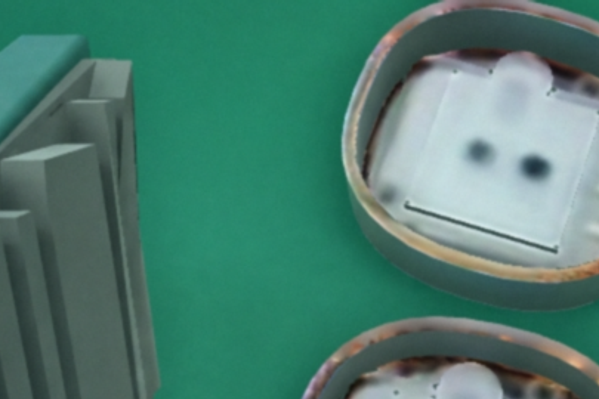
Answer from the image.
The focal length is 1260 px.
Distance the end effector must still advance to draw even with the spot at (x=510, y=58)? 38 mm
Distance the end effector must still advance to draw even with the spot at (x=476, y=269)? 19 mm
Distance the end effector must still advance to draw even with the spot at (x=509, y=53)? 39 mm
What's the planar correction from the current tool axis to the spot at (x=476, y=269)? right: 3 mm / down: 12 mm
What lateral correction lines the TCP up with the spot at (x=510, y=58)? right: 6 mm
